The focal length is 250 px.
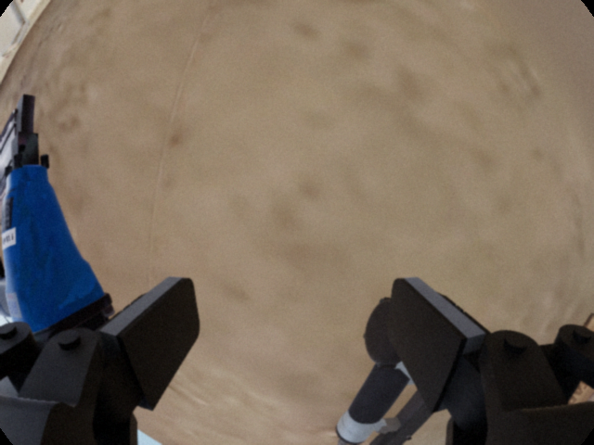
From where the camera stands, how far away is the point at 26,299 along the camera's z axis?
3.60 inches

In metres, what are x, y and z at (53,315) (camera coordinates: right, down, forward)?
(-0.173, 0.066, 0.107)

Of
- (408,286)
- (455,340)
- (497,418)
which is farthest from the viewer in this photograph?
(408,286)

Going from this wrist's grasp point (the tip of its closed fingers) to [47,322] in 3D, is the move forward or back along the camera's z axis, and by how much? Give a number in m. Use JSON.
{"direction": "forward", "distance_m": 0.028}

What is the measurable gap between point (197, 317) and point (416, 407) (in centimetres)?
25.5

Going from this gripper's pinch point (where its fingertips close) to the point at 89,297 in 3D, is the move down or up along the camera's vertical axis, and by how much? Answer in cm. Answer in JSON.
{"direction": "down", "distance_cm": 3.4}

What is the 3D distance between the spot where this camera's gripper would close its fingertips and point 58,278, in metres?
0.184

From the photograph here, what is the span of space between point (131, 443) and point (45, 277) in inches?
6.75

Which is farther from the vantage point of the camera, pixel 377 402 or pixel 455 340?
pixel 377 402

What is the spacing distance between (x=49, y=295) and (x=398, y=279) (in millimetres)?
214

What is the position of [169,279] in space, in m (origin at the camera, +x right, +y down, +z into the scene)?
(-0.038, 0.017, 0.066)

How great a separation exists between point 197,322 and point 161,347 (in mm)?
24

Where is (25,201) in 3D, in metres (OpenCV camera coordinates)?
(-0.204, -0.016, 0.106)

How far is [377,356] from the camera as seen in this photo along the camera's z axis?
152mm

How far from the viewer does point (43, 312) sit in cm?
10.0

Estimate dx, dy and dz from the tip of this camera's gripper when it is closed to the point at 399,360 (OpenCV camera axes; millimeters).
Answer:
(72, 68, 71)

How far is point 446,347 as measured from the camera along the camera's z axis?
40 mm

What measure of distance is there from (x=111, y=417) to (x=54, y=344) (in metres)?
0.018

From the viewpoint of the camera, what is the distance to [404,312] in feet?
0.206

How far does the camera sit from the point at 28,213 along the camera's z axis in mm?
107

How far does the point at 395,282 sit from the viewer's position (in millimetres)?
71

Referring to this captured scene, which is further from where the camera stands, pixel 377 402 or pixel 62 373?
pixel 377 402

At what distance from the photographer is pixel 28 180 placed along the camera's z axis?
0.111 metres

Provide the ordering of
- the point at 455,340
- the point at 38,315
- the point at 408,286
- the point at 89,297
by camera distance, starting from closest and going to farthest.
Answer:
1. the point at 455,340
2. the point at 408,286
3. the point at 38,315
4. the point at 89,297

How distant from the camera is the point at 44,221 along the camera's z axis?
4.71 inches

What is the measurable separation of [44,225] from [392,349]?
269 mm
